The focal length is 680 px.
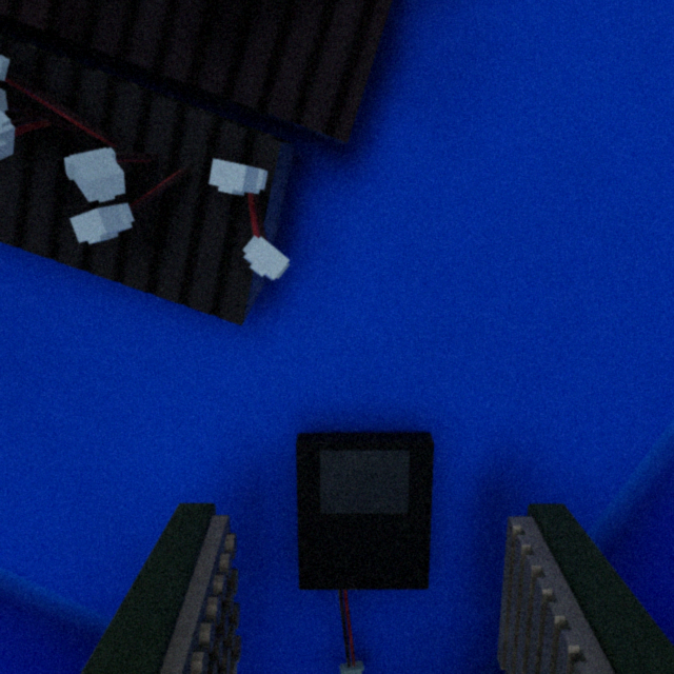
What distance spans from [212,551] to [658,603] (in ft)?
0.288

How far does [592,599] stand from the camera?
69 mm

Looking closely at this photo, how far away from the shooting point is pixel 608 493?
131mm

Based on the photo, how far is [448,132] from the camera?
0.372 feet

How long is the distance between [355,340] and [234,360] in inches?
0.89

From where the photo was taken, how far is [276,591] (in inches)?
5.40

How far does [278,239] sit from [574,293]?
5.3cm

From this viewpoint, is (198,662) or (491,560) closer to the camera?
(198,662)

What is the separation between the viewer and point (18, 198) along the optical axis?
85mm

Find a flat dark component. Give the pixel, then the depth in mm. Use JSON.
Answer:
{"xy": [354, 483], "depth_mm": 123}

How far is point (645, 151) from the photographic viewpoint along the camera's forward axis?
11.4 centimetres

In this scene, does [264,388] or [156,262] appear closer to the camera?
[156,262]

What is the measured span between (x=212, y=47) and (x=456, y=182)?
0.050 meters

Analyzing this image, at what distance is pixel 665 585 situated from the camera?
4.82 inches

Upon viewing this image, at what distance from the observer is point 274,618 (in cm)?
13.9

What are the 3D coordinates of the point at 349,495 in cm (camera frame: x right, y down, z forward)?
(0.2, 2.9, 12.4)

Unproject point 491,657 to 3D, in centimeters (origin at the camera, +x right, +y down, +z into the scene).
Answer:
(3.2, 6.7, 14.1)
